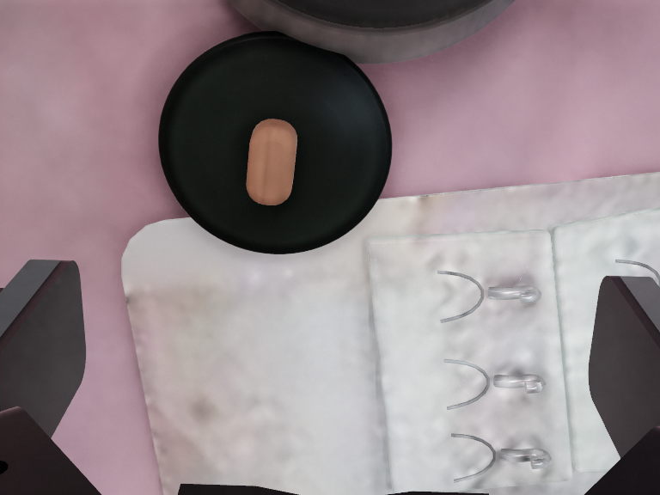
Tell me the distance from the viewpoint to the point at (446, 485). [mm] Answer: 261
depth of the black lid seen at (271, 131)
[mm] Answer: 216
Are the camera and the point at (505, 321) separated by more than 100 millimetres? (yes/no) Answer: Yes.
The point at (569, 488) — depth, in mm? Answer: 265
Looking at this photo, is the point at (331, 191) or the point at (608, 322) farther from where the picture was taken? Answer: point at (331, 191)
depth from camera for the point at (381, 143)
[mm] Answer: 229
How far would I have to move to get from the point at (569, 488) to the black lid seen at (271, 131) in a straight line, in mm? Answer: 138
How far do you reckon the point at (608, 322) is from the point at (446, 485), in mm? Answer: 132
